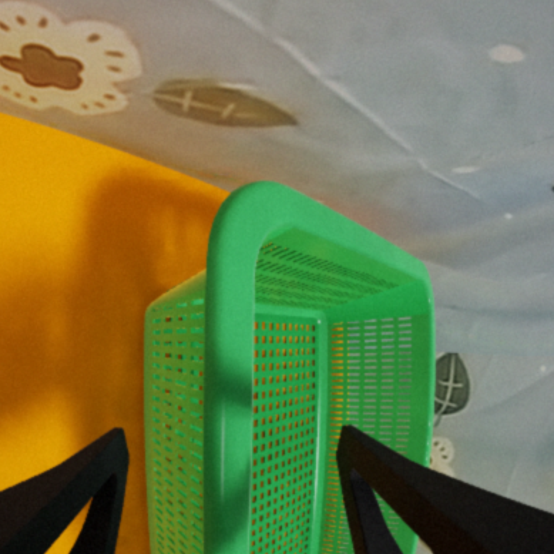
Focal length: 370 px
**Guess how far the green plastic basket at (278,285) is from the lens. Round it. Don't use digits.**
twenty-three centimetres

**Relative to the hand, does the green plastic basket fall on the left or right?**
right

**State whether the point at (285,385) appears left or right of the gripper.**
right

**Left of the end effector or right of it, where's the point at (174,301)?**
left

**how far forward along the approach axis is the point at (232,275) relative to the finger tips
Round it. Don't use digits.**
two centimetres

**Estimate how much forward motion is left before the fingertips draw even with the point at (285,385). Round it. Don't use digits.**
sixteen centimetres

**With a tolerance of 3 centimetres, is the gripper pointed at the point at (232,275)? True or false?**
false

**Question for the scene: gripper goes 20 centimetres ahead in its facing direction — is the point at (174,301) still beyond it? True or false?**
false

